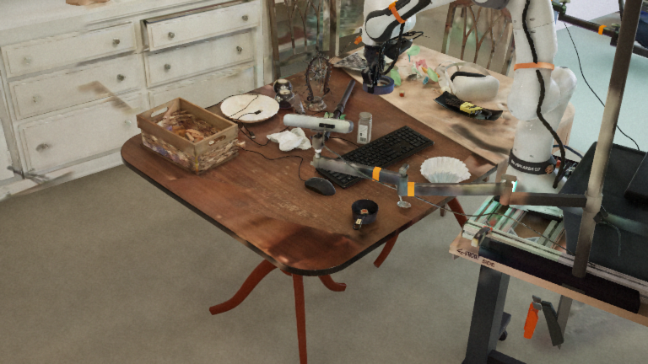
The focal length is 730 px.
From the camera's viewpoint, is the chair located at [273, 32] closer in than the wicker wooden crate located at [197, 163]? (yes/no)
no
The black keyboard located at [402, 136] is it farther from camera than the white furniture located at [51, 135]? (yes/no)
no
how far past the spot at pixel [647, 305] is the curved black tray located at [495, 116], depth-wise
In m, please.
Roughly 0.89m.
